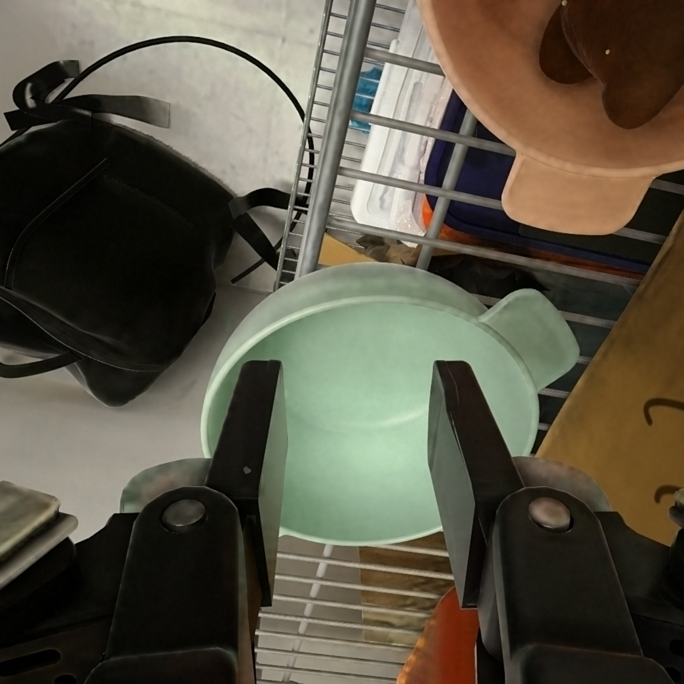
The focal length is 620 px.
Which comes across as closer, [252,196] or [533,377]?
[533,377]

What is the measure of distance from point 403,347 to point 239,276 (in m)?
0.84

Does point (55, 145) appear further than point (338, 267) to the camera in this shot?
Yes

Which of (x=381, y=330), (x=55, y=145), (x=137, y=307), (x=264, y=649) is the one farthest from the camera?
(x=55, y=145)

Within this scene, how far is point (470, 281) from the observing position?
652 mm

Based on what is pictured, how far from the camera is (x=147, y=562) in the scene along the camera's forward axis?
64 mm

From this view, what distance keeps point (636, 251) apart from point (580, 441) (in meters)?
0.47

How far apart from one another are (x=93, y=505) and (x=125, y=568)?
26.09 inches

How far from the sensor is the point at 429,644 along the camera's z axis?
348 millimetres

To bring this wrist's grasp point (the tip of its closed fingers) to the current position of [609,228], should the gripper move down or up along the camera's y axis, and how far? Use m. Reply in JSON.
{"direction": "up", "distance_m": 0.045}

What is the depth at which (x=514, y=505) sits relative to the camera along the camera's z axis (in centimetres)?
7.2

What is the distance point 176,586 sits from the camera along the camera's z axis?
6.1cm

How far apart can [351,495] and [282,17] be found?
0.78 metres

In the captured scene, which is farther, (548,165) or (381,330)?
(381,330)

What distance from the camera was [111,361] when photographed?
0.68 m

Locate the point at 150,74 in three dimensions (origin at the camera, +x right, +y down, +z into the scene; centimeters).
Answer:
(-27.4, -38.3, 88.9)

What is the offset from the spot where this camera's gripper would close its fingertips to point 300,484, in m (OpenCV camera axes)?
(-0.021, 0.049, 0.149)

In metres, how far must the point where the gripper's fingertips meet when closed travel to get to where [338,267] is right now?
0.10

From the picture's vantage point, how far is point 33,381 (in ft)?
2.62

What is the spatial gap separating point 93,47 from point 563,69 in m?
0.87

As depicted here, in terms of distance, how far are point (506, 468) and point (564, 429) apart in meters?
0.21

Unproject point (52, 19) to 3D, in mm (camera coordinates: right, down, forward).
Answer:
(-396, -441, 847)

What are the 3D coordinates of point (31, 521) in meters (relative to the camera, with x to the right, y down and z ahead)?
(-0.032, 0.019, 0.064)

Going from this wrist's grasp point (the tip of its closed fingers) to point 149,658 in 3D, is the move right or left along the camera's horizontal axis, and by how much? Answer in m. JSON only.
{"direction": "left", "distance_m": 0.019}

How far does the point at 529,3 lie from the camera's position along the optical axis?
189mm

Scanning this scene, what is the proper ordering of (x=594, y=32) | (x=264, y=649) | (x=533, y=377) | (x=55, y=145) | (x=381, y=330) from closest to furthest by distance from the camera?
(x=594, y=32), (x=533, y=377), (x=381, y=330), (x=264, y=649), (x=55, y=145)

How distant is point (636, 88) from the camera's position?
15.0 centimetres
